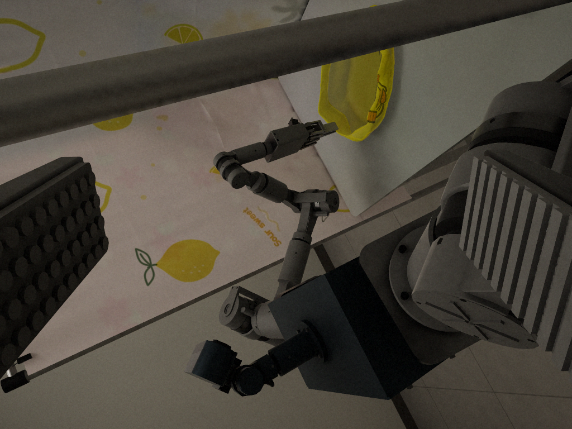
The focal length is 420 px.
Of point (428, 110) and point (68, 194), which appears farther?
point (428, 110)

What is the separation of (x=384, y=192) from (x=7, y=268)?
1.19 m

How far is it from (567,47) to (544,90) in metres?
0.52

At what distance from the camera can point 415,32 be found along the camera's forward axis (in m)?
0.25

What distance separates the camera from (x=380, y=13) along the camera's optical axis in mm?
235

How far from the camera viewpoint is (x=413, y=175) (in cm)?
108.5

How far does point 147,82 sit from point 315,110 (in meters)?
1.22

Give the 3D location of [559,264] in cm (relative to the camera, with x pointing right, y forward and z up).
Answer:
(4.0, 6.1, -0.7)

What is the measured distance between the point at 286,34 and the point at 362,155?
1.05 metres

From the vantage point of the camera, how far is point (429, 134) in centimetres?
98.2

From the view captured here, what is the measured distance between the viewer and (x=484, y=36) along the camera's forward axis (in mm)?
783

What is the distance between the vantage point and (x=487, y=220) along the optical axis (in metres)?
0.08

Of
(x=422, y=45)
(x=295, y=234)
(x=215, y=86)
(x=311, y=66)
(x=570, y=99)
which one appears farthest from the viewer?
(x=295, y=234)

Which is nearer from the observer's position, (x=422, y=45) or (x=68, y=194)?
(x=68, y=194)

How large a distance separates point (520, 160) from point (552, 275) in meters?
0.03

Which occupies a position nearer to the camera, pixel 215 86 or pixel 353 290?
pixel 215 86

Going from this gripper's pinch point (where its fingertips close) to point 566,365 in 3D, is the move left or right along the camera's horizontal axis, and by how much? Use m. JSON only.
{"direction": "right", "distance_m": 0.041}

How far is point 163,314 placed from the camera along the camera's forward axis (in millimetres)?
1145

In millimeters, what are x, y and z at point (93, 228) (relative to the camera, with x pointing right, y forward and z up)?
(-41, 90, -3)

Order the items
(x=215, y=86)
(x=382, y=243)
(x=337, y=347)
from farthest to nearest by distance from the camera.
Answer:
1. (x=337, y=347)
2. (x=382, y=243)
3. (x=215, y=86)

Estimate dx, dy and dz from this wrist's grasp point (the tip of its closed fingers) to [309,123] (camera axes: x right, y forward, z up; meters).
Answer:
(0.059, 0.947, 0.222)

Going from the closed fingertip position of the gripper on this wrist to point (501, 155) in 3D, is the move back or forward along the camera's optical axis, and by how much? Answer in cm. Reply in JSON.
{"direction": "back", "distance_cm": 2.0}

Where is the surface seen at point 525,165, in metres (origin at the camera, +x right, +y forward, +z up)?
(0.045, 0.079, 0.009)

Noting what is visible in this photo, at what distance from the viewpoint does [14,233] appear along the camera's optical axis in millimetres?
64

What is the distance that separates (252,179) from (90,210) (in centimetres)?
92.4

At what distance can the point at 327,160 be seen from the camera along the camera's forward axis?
1402 mm

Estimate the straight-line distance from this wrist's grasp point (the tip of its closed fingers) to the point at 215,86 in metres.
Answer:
0.11
